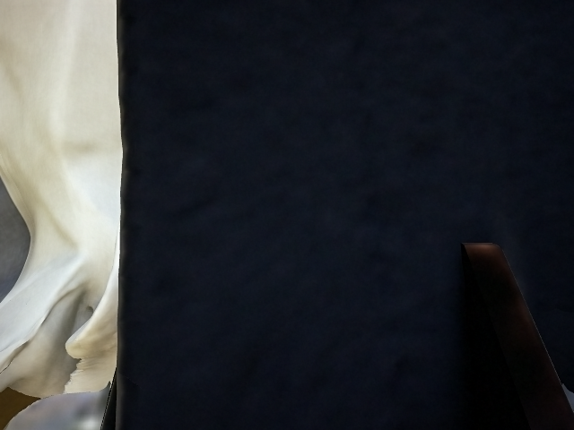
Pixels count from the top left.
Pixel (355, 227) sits 88 millimeters from the camera.
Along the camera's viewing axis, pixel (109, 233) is 202 millimeters out.
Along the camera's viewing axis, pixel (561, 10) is 99 millimeters out.
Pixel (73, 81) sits 190 millimeters from the camera.
